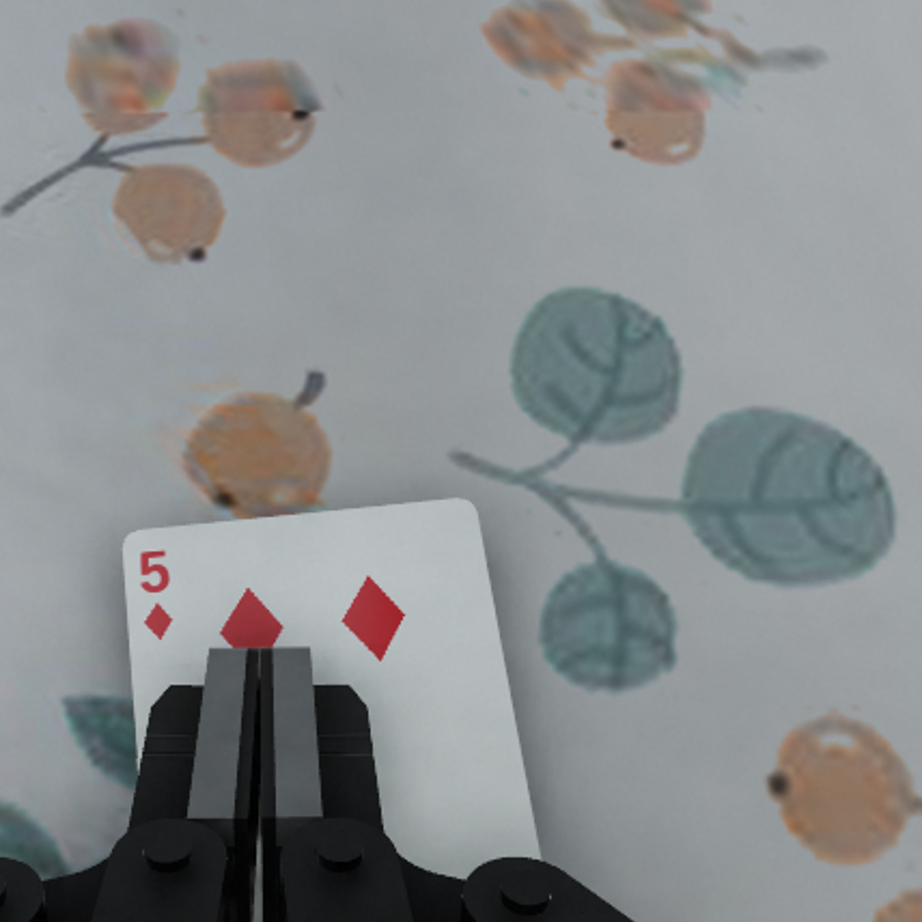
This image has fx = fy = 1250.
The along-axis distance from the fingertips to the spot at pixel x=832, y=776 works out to 16 mm.
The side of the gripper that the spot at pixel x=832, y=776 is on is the right.
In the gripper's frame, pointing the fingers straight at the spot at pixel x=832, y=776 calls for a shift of 87 mm to the right and 20 mm down.
